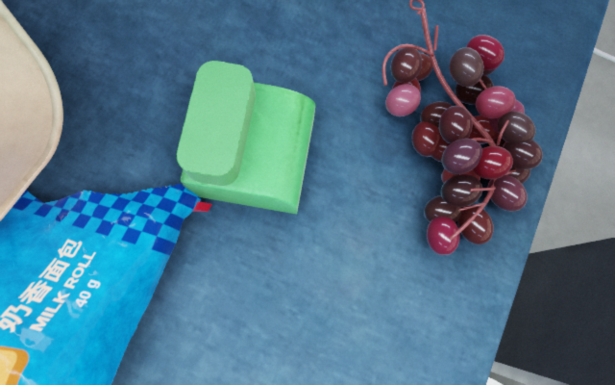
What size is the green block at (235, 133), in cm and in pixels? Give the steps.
True span: about 6.9 cm
Endpoints: (183, 124), (309, 147)
Apparent span = sqrt((309 - 183)^2 + (147 - 124)^2) = 128 px
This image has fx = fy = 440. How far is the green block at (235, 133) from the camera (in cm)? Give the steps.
Depth = focal length * true span / apparent span = 440 * 6.9 / 128 = 23.7 cm
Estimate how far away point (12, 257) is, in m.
0.207
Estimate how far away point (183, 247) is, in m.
0.255
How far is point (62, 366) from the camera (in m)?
0.181
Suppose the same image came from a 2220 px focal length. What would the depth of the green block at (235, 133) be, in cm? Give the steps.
Depth = focal length * true span / apparent span = 2220 * 6.9 / 128 = 119.7 cm
